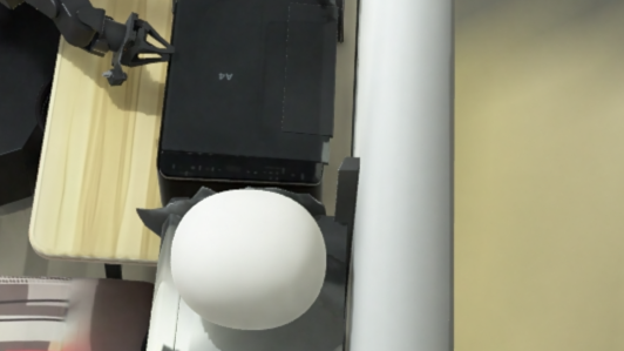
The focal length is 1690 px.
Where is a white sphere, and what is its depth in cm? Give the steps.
Pixel: (253, 254)
Opposite edges: (171, 260), (325, 260)
Size in pixels = 325 - 171 = 154 px
True size ≈ 24.5 cm
Distance from the camera = focal length × true size / size in pixels = 1690 × 24.5 / 154 = 268.9 cm
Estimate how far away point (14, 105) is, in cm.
396.5
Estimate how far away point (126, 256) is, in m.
3.152
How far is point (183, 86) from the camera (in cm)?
318.0
